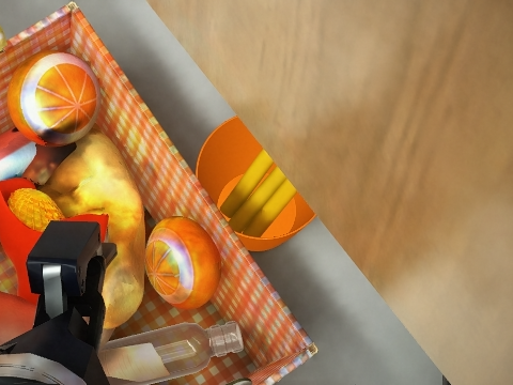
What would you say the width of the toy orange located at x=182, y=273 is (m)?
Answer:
approx. 0.05 m
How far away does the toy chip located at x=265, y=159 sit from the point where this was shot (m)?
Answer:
approx. 1.64 m
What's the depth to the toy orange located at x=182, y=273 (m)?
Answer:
approx. 1.57 m
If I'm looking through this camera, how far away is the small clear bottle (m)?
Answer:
approx. 1.60 m
